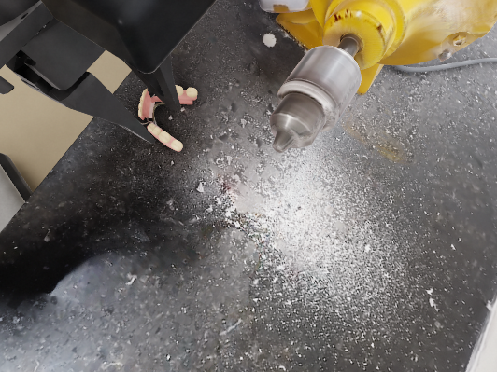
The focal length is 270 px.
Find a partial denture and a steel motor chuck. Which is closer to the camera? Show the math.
Partial denture: pixel (147, 111), depth: about 23.3 cm
Steel motor chuck: pixel (318, 104), depth: about 14.4 cm
Depths: 14.4 < 23.3
Closer to the camera: steel motor chuck
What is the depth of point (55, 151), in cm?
101.6
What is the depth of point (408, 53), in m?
0.210
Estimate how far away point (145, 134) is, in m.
0.187
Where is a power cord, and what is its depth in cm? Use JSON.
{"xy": [473, 62], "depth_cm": 34.0}
